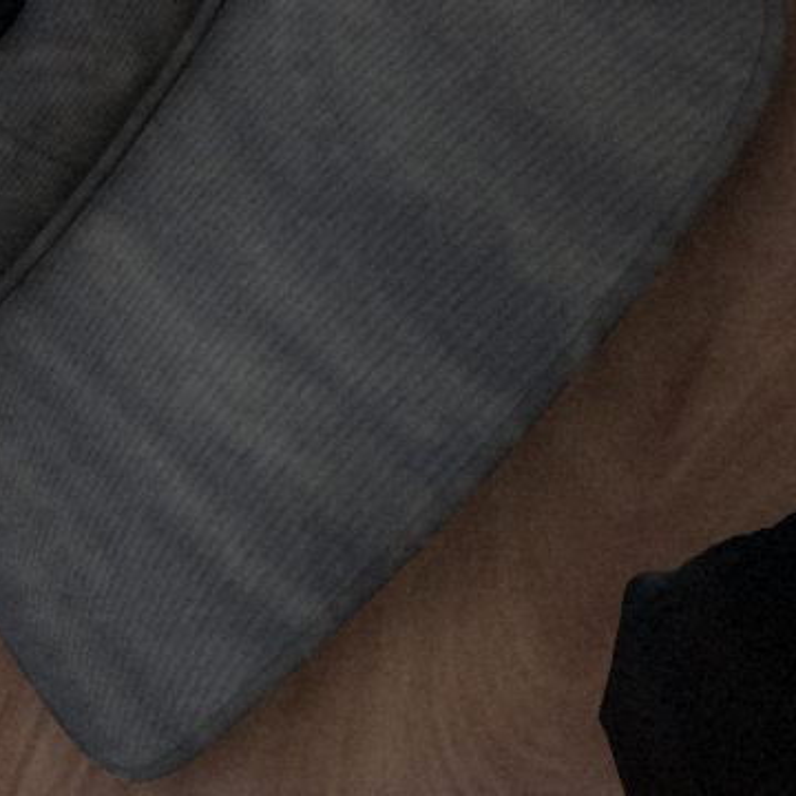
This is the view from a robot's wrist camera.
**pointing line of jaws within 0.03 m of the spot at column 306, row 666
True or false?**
False

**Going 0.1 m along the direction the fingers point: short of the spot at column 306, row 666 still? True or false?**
False

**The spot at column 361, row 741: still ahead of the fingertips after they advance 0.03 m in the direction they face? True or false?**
True

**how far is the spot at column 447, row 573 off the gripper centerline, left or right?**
0.027 m to the right

